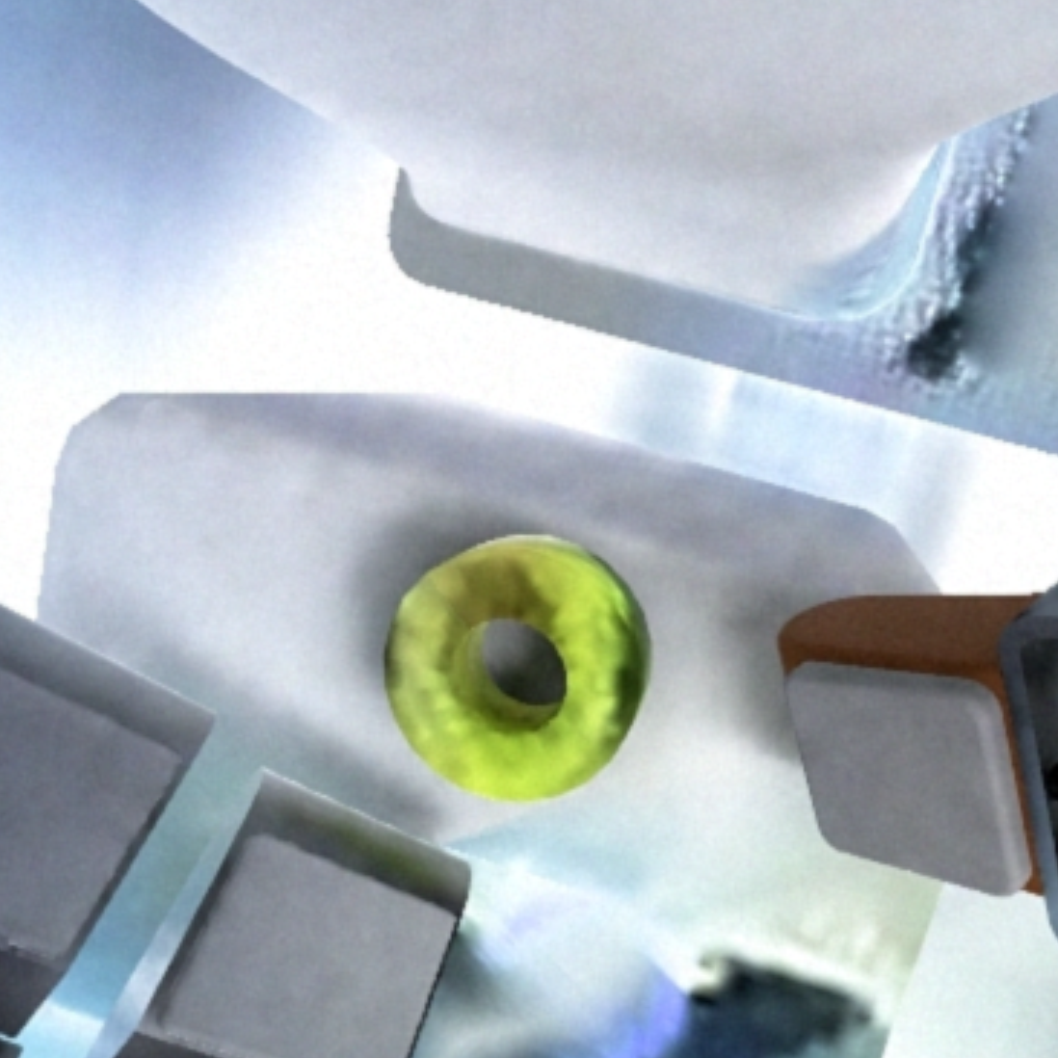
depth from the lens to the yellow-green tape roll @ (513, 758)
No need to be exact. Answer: 12 centimetres
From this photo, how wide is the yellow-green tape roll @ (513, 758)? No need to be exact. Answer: 3 centimetres
